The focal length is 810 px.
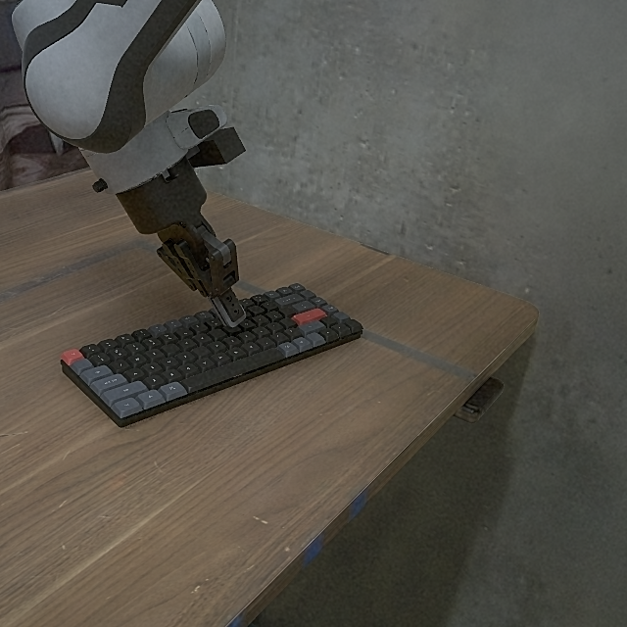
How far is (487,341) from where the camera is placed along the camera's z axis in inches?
36.94

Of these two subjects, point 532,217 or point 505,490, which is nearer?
point 532,217

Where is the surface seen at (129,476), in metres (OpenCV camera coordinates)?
(-0.151, 0.134, 0.670)

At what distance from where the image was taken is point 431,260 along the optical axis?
3.640 feet

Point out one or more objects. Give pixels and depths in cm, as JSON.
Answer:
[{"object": "black keyboard", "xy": [130, 365], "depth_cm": 78.4}]

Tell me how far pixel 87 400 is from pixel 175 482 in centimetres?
14.3

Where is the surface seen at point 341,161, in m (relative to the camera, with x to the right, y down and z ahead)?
(0.039, -0.213, 1.141)

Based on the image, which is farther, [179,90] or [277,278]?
[277,278]

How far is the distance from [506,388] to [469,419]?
0.878 feet

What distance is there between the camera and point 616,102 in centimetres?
90.6

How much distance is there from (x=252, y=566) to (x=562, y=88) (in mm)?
649

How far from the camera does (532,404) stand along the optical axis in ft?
3.58

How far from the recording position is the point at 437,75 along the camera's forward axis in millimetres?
1018

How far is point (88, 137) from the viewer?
1.941 ft

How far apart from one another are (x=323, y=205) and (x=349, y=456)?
0.54 m

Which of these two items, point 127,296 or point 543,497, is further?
point 543,497

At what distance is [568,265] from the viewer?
100.0 cm

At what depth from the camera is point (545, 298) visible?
1.03m
